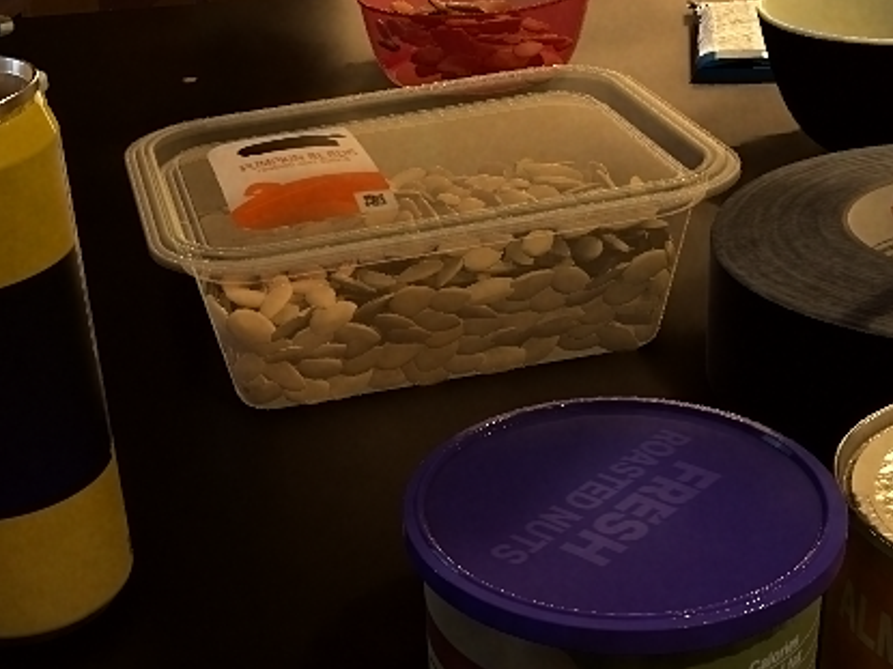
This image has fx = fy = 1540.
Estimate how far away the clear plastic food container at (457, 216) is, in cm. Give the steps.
True span ≈ 17.2 cm
Edge pixels: (182, 273), (737, 180)
Span in the image = √((737 − 182)² + (273 − 180)²) = 563 px
Depth = focal length × true span / span in the image = 1540 × 17.2 / 563 = 47.0 cm
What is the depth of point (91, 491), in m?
0.395
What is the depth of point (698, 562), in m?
0.299
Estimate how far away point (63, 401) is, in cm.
37.9
